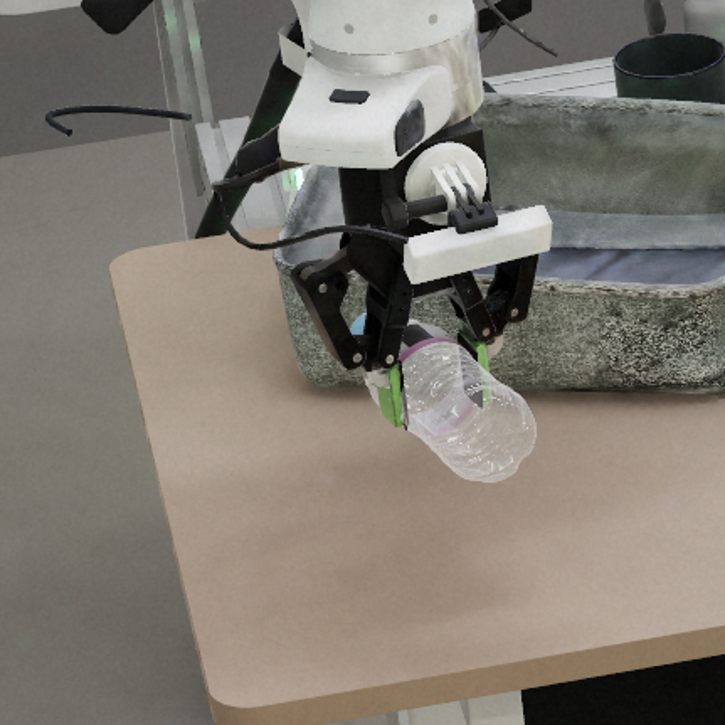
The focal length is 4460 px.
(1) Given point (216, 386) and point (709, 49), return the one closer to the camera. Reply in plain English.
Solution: Going with point (216, 386).
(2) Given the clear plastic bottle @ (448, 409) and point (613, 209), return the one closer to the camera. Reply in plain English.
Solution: Going with the clear plastic bottle @ (448, 409).
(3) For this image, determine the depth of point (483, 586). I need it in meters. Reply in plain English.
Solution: It's 2.42 m away.
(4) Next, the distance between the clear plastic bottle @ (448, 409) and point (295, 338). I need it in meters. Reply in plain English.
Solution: Roughly 0.29 m in a straight line.
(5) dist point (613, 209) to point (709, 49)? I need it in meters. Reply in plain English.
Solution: I'd say 0.43 m.
